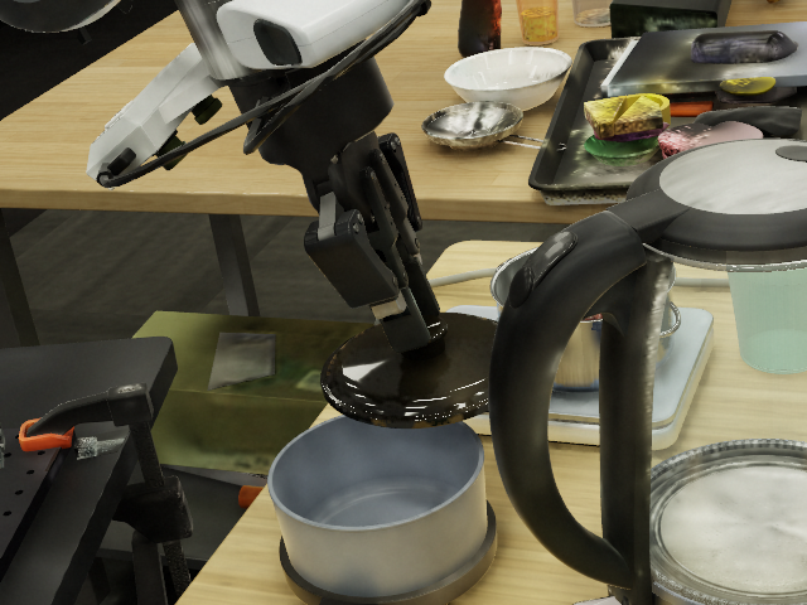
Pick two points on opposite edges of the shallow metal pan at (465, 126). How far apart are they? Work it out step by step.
Actual size ≈ 11.7 cm
Edges: (421, 127), (520, 125)
Size in pixels = √((520 − 421)² + (127 − 125)²) = 99 px
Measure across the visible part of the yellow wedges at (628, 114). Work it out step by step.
Actual size ≈ 7.8 cm
Edges: (587, 121), (660, 109)
Size in pixels = √((660 − 587)² + (121 − 109)²) = 74 px
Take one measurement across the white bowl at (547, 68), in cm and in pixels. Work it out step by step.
Actual size ≈ 14.5 cm
Edges: (445, 78), (563, 78)
Size in pixels = 563 − 445 = 118 px
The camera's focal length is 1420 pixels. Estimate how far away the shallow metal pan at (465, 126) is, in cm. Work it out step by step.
Distance from the camera = focal length × actual size ÷ size in pixels = 1420 × 11.7 ÷ 99 = 167.8 cm
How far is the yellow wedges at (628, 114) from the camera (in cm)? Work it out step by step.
Distance from the camera = focal length × actual size ÷ size in pixels = 1420 × 7.8 ÷ 74 = 149.7 cm
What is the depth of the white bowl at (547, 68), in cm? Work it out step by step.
Distance from the camera = focal length × actual size ÷ size in pixels = 1420 × 14.5 ÷ 118 = 174.5 cm
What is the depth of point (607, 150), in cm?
155.8
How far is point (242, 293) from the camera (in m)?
2.50
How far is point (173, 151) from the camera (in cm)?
63.1
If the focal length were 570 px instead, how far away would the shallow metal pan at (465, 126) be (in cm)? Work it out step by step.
Distance from the camera = focal length × actual size ÷ size in pixels = 570 × 11.7 ÷ 99 = 67.4 cm
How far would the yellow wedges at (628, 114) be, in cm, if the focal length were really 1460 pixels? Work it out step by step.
Distance from the camera = focal length × actual size ÷ size in pixels = 1460 × 7.8 ÷ 74 = 153.9 cm
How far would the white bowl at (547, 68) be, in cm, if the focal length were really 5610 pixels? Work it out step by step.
Distance from the camera = focal length × actual size ÷ size in pixels = 5610 × 14.5 ÷ 118 = 689.4 cm
